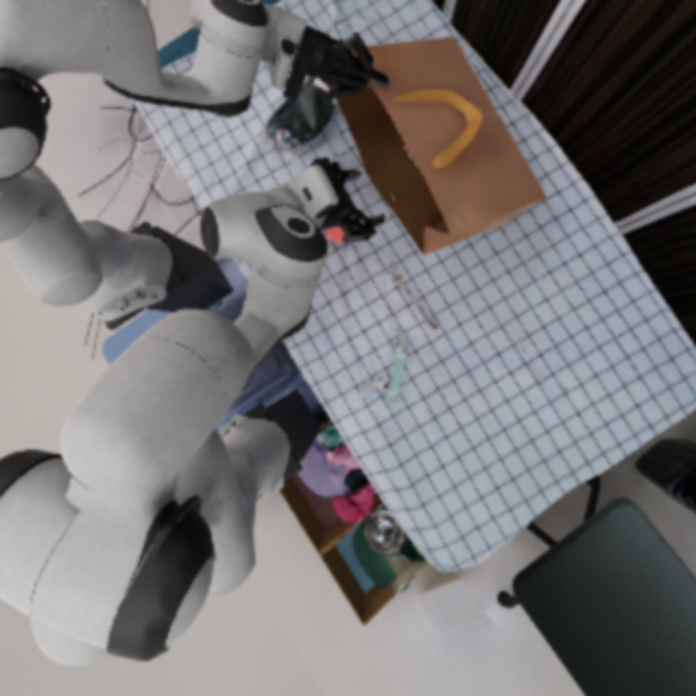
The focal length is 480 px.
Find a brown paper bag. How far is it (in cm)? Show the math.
Position in the image: (459, 206)
Edge pixels: (375, 45), (484, 232)
Size in the image = √((484 - 375)² + (232 - 45)²) = 216 px
Real size ≈ 42.0 cm
Distance from the camera = focal length · real size / size in the image = 480 · 42.0 / 216 = 93.3 cm
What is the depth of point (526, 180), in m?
0.96
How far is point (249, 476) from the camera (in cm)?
80.4
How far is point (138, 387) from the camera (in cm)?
38.0
